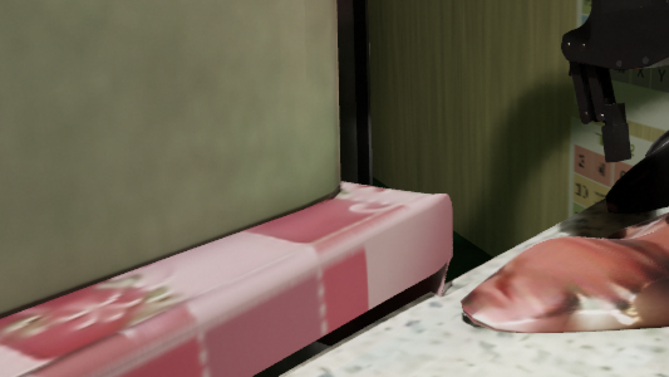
Query: For this image, is the spot at x=291, y=52 less than 40 inches away from the camera?
Result: yep
Query: How far does the camera sit from the reddish-brown cloth at x=570, y=288? Reply in plain English.
Result: The distance between the camera and the reddish-brown cloth at x=570, y=288 comes out to 19.1 inches.
Query: From the camera, how far is the spot at x=69, y=132? Reply in plain English.
Result: The spot at x=69, y=132 appears at a camera distance of 16.3 inches.
Query: For this image, determine the depth of the spot at x=620, y=373. Reply in plain English.
Result: The image puts the spot at x=620, y=373 at a depth of 16.9 inches.
Query: What's the range from the camera to the spot at x=68, y=1? Reply in plain English.
Result: From the lens, the spot at x=68, y=1 is about 15.8 inches away.
Query: Give me the depth of the spot at x=547, y=355. Reply in plain English.
Result: The scene depth at the spot at x=547, y=355 is 17.8 inches.
